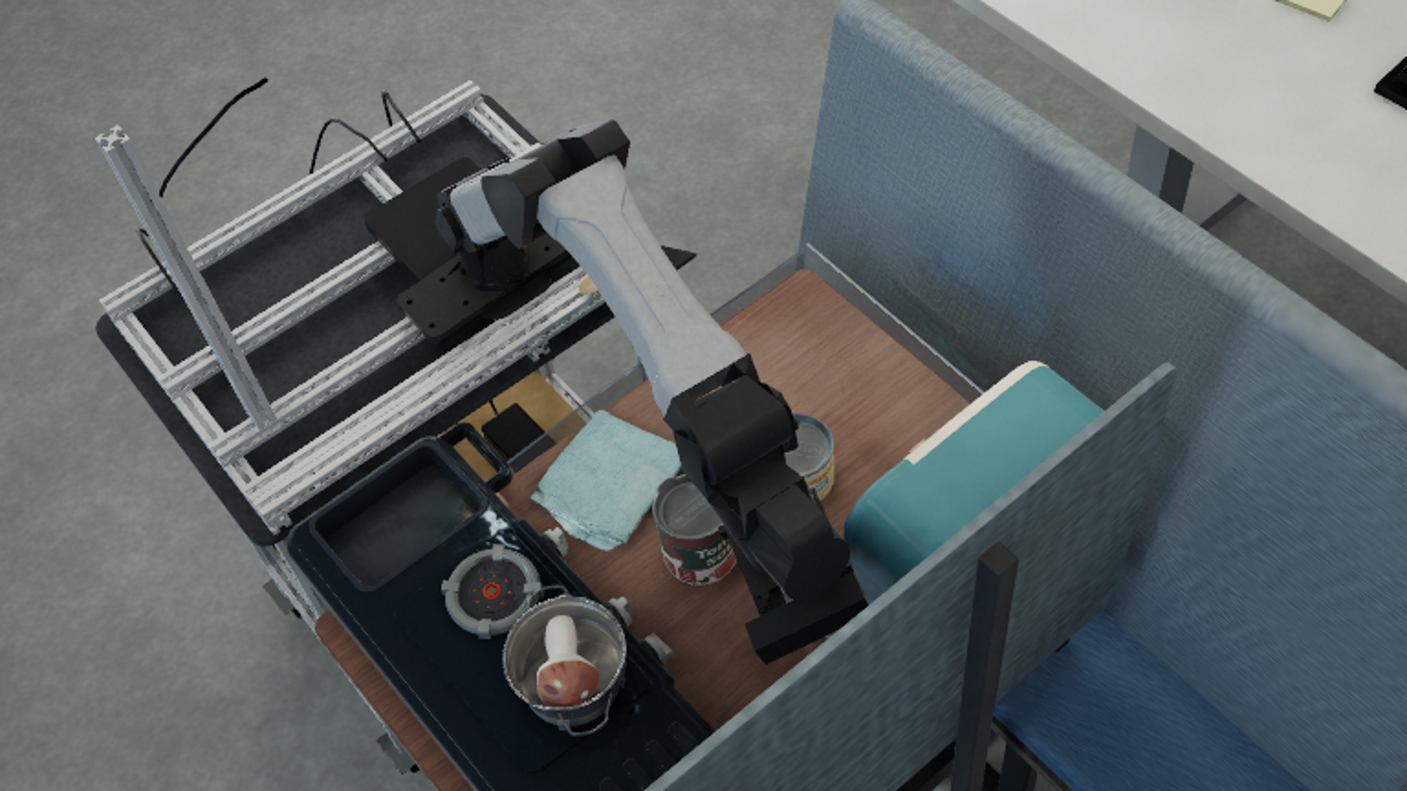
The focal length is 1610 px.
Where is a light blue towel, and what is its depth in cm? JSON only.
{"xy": [610, 489], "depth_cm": 145.5}
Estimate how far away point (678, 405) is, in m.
1.125
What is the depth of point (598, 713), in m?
1.282
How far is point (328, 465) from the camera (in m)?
1.500
